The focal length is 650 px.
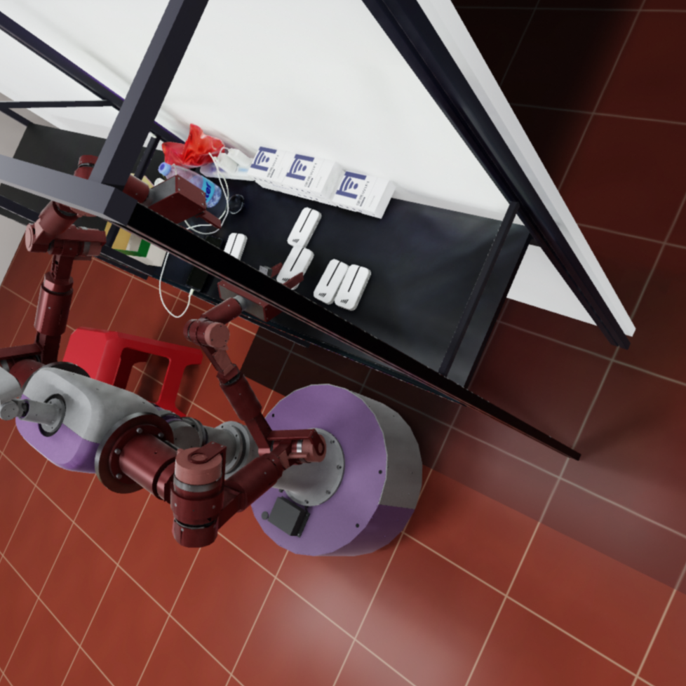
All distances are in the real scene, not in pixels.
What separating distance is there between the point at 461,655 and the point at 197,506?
124.7cm

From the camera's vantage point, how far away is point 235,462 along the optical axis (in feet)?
5.689

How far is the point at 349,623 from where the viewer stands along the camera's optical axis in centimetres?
223.2

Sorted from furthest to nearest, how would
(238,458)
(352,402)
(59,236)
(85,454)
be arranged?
(352,402) → (238,458) → (59,236) → (85,454)

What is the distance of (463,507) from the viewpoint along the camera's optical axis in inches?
83.83

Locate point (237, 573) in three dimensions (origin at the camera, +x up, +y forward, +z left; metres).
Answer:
(-0.910, 2.542, 0.416)

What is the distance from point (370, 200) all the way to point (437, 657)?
1.442 metres

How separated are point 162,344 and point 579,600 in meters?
1.903

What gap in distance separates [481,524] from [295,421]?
2.292ft

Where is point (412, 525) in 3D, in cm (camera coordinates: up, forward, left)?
(-62.6, 220.7, -23.8)

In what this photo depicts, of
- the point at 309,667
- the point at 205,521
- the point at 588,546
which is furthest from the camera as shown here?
the point at 309,667

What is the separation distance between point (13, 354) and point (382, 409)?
3.690ft

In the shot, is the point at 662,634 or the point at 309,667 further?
the point at 309,667

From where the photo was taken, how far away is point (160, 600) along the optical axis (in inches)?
106.92

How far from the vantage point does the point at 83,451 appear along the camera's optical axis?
1279 mm

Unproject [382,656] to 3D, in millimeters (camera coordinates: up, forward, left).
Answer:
(-1042, 2137, -131)

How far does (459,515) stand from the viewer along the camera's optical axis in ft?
6.992

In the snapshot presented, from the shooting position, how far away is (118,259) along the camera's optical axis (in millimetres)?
1886

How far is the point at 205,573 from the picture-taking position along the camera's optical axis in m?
2.626

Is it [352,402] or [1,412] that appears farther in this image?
[352,402]

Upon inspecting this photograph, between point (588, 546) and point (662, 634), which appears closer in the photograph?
point (662, 634)

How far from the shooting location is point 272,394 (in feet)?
8.843

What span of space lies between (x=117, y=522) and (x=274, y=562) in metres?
0.933
